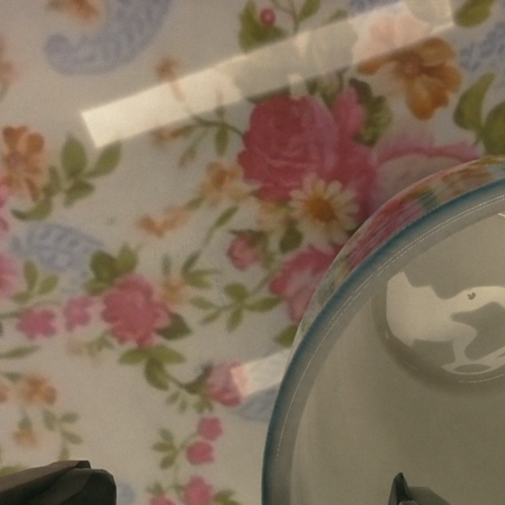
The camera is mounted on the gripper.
Follow the gripper's pointing line: does it get within 3 centimeters of point (17, 70)? -> Nope.
Sideways adjustment for point (131, 308) (cm)? Tell me briefly. -> Close to 4.4 centimeters left.
From the fingertips, how far forward (along the gripper axis) is point (17, 70) (cm)? Tell me briefly. -> 11.3 centimeters forward.
Along the approach direction, how far is point (131, 308) past the fingertips (cm)? Tell me briefly. -> 9.2 centimeters from the fingertips.
